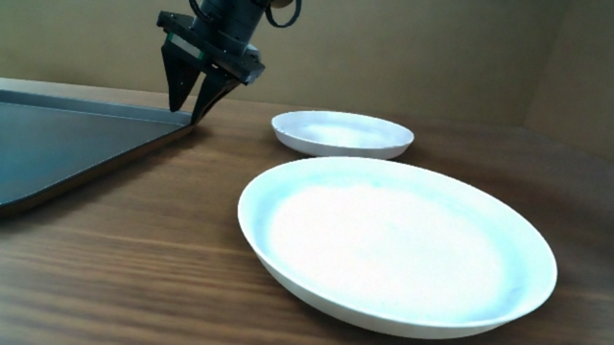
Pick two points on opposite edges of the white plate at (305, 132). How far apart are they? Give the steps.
True size ≈ 17.7 cm
Edge pixels: (274, 131), (414, 138)
Size in pixels = sqrt((414 - 274)^2 + (138 - 131)^2) = 140 px
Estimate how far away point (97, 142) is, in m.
0.333
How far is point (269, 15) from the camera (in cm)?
33.1
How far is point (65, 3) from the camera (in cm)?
61.1
